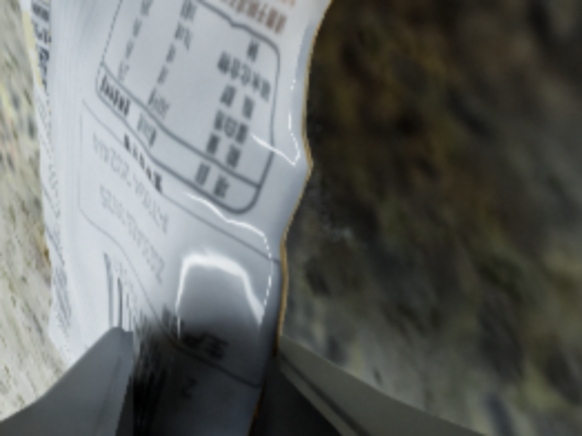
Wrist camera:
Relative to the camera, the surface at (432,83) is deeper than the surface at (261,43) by 0.038 meters.
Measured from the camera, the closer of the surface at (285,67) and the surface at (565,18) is the surface at (285,67).
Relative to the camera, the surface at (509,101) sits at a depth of 0.121 meters.
